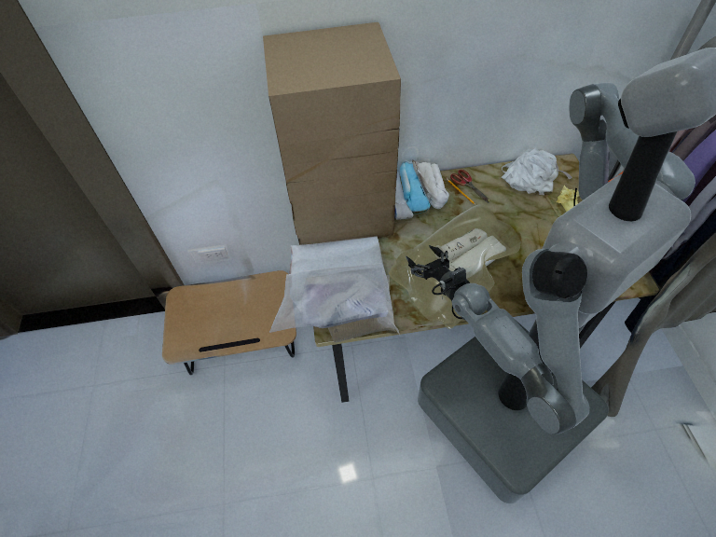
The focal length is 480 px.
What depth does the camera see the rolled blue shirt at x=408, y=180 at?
Maybe 194 centimetres.
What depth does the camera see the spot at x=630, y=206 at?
Maybe 106 centimetres.
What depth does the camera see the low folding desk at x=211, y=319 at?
Maybe 223 centimetres.
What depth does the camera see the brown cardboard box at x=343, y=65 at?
Maybe 136 centimetres.
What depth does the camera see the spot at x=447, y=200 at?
Maybe 196 centimetres.
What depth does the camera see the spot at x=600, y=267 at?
Maybe 105 centimetres.
